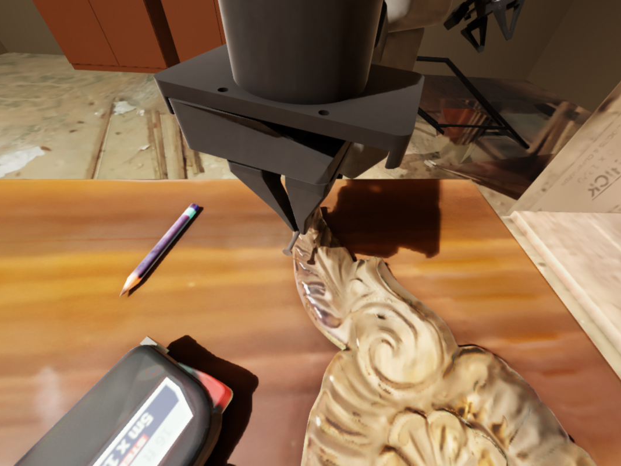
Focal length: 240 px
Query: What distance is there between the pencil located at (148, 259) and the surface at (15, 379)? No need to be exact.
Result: 9 centimetres.
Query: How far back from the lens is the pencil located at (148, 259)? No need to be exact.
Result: 20 centimetres.
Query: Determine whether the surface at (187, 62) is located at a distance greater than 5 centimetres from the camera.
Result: Yes.
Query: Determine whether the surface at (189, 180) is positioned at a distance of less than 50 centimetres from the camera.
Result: Yes.
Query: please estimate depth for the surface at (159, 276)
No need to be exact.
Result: 20 centimetres.
